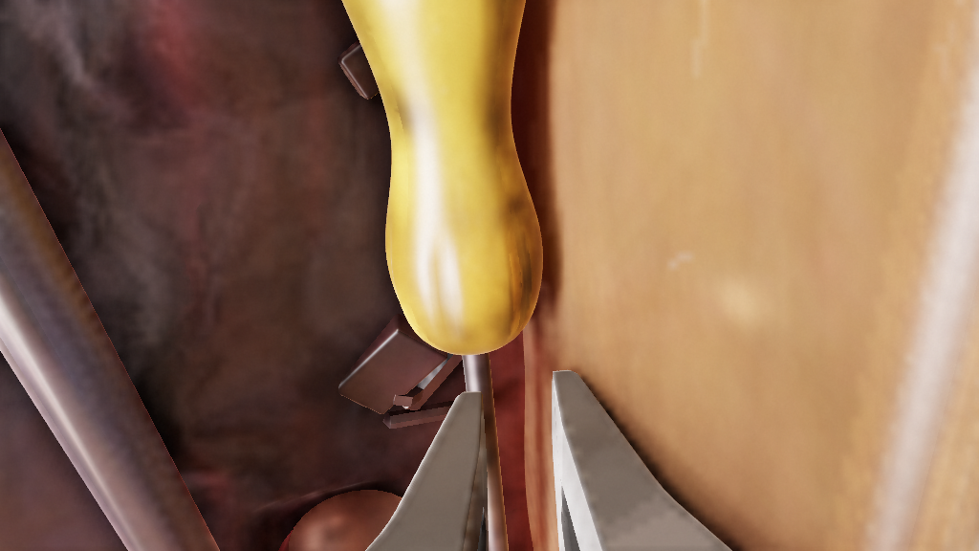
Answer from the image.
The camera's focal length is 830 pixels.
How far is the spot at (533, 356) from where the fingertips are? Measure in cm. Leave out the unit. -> 1.7
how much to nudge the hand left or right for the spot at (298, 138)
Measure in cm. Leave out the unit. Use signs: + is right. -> -2.7
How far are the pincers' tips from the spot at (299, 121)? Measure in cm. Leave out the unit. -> 4.9
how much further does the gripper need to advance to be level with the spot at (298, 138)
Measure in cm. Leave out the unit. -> 0.8
